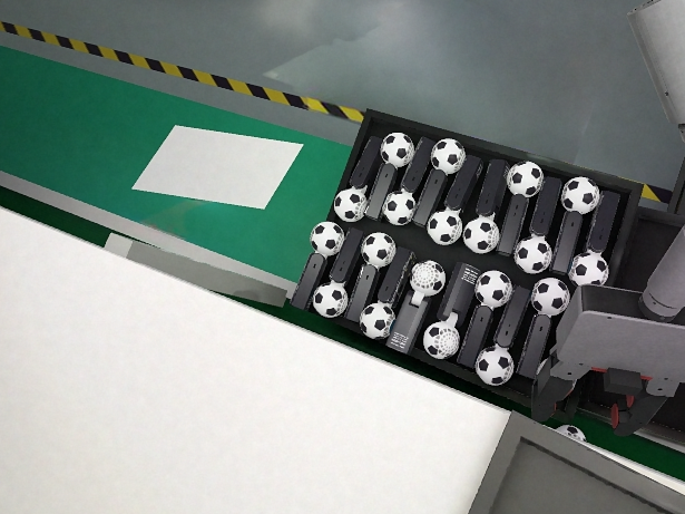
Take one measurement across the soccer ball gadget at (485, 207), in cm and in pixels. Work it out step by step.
True span ≈ 17.8 cm
Edge pixels: (478, 252), (493, 159)
Span in pixels = √((493 − 478)² + (252 − 159)²) = 94 px
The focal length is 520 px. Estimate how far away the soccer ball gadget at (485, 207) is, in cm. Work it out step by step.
Distance from the camera = focal length × true span ÷ span in pixels = 520 × 17.8 ÷ 94 = 98.5 cm
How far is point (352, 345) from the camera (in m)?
1.160
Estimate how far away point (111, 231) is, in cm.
135.8
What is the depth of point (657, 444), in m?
0.993
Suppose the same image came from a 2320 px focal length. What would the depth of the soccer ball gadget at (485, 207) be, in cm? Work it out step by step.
Distance from the camera = focal length × true span ÷ span in pixels = 2320 × 17.8 ÷ 94 = 439.3 cm
